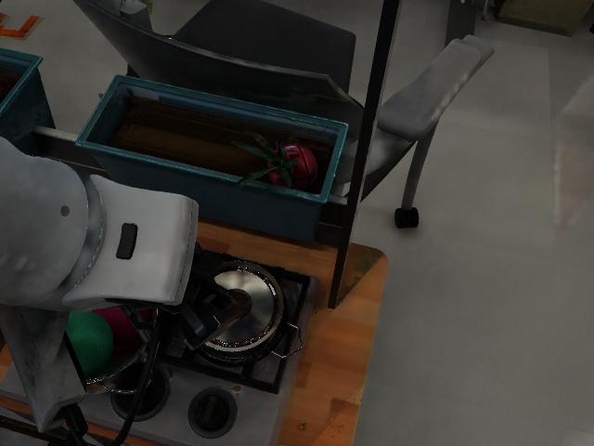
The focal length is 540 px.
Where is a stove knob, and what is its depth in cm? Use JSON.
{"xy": [208, 412], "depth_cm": 53.2}
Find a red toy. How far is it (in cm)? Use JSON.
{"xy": [299, 173], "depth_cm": 53.2}
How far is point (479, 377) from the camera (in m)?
1.171
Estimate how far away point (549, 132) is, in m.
1.555
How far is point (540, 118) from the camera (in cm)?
158.4
